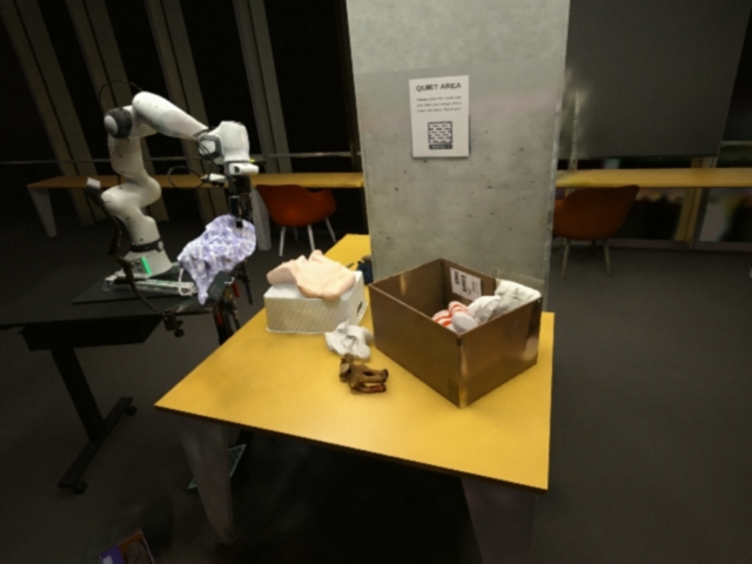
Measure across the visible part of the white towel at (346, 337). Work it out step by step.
True span ≈ 17.1 cm
Edge pixels: (325, 333), (368, 342)
Span in the image = √((368 − 325)² + (342 − 333)²) = 44 px
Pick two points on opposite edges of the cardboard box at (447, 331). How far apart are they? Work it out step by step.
True span ≈ 60.3 cm
Edge pixels: (370, 302), (534, 365)
Span in the image = √((534 − 370)² + (365 − 302)²) = 176 px
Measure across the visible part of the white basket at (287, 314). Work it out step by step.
True span ≈ 43.4 cm
Edge pixels: (266, 314), (366, 298)
Span in the image = √((366 − 266)² + (314 − 298)²) = 101 px
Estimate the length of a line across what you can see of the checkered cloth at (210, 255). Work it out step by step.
True span ≈ 15.1 cm
Edge pixels: (190, 242), (232, 270)
Span in the image = √((232 − 190)² + (270 − 242)²) = 50 px
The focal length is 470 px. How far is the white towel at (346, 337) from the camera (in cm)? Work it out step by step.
Depth = focal length × true span / span in the image = 470 × 17.1 / 44 = 182.7 cm
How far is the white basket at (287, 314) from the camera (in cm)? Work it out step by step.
Depth = focal length × true span / span in the image = 470 × 43.4 / 101 = 202.0 cm
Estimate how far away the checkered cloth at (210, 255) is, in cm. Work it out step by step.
Depth = focal length × true span / span in the image = 470 × 15.1 / 50 = 141.9 cm
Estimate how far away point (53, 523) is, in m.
2.084
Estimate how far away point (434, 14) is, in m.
1.618
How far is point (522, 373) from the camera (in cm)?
158.9
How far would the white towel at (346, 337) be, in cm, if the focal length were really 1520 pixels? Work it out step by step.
Depth = focal length × true span / span in the image = 1520 × 17.1 / 44 = 590.7 cm
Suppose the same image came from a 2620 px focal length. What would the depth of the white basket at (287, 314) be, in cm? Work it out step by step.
Depth = focal length × true span / span in the image = 2620 × 43.4 / 101 = 1125.8 cm
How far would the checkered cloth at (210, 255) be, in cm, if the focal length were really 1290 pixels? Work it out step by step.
Depth = focal length × true span / span in the image = 1290 × 15.1 / 50 = 389.6 cm
